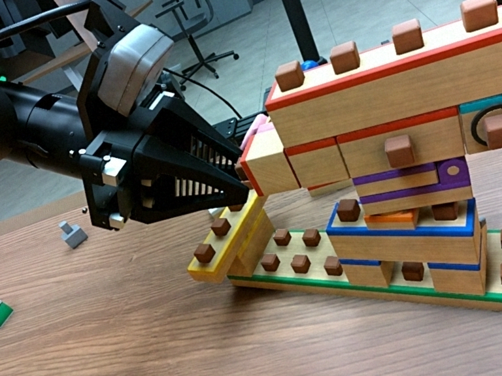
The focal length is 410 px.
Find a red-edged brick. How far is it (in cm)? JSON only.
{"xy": [388, 152], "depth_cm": 21.8}
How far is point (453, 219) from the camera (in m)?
0.252
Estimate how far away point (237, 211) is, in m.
0.391
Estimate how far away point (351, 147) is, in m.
0.234
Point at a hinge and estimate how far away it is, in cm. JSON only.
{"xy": [398, 192], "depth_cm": 24.7}
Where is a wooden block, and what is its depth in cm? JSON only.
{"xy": [257, 162], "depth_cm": 25.7}
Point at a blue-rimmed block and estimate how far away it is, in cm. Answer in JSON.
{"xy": [457, 241], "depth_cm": 25.1}
